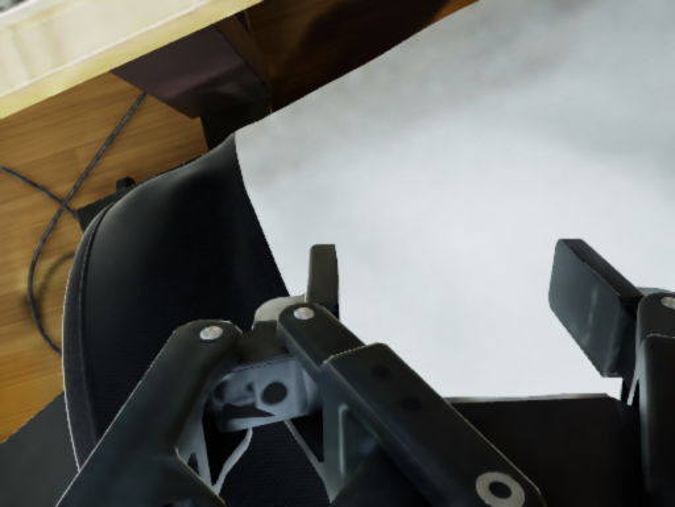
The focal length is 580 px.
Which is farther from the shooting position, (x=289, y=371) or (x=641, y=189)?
(x=641, y=189)

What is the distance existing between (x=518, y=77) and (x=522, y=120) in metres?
0.027

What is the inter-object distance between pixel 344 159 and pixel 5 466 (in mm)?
585

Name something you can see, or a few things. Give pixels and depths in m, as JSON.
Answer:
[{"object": "cable", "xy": [53, 197], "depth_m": 1.094}]

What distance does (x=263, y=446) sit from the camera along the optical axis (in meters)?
0.266

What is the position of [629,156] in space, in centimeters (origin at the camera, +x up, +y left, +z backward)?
(4.1, -12.5, -24.7)

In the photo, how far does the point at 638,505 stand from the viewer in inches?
3.00

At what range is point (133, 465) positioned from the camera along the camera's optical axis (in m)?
0.081

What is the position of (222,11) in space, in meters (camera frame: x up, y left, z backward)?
(0.144, 0.069, -0.344)

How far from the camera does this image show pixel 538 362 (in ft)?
0.830

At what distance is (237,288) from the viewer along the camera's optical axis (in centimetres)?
28.5

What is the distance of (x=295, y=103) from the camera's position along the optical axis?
35.8 cm

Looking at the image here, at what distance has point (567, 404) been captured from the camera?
97 mm

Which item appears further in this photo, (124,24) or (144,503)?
(124,24)

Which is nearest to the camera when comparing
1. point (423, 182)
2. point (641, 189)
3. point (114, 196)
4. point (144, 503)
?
point (144, 503)

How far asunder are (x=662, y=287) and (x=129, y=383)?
0.243m

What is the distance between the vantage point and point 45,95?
0.359m

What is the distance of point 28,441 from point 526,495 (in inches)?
27.50
